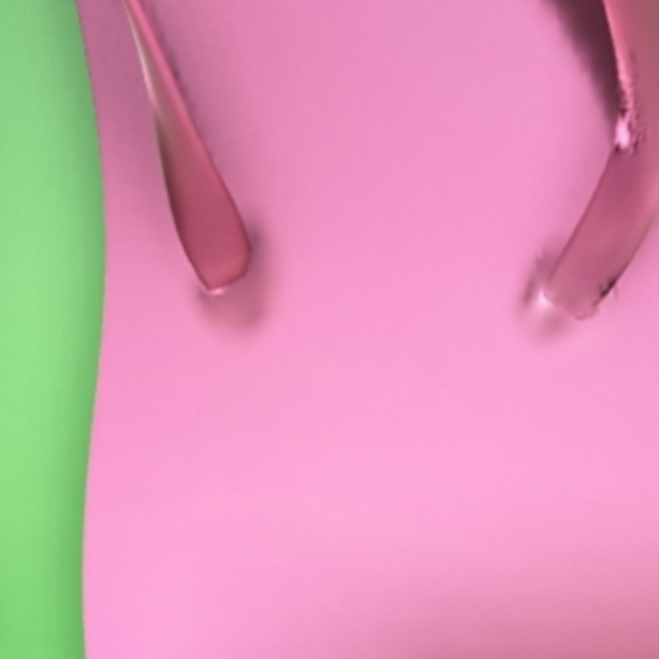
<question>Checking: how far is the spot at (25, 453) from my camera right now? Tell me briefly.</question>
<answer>It's roughly 18.3 centimetres from the lens.</answer>
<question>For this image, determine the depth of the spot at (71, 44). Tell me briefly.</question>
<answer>Roughly 18.1 centimetres from the viewpoint.</answer>
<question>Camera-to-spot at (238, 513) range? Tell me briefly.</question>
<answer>Approximately 17.1 centimetres.</answer>
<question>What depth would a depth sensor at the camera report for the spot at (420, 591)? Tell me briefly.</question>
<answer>Depth: 17.0 centimetres.</answer>
